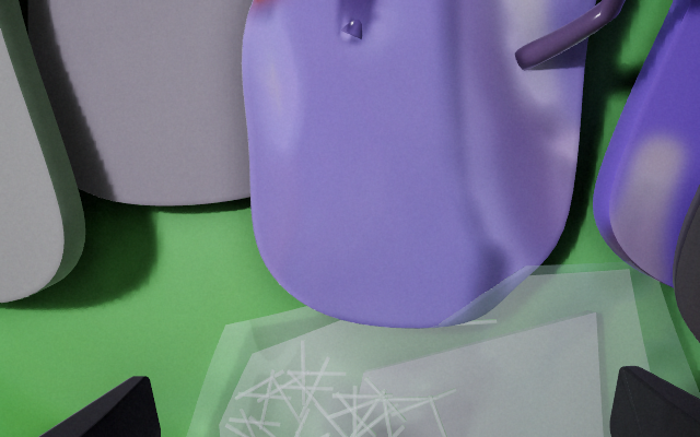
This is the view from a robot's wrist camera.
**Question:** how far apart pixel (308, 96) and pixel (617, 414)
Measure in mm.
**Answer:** Approximately 84 millimeters

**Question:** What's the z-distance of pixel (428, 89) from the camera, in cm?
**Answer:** Approximately 14 centimeters

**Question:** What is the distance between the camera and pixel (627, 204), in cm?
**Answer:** Approximately 15 centimeters

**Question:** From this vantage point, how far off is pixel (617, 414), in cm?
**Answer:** Approximately 11 centimeters

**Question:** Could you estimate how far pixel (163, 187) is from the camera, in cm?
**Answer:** Approximately 15 centimeters

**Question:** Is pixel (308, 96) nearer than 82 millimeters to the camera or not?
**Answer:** No

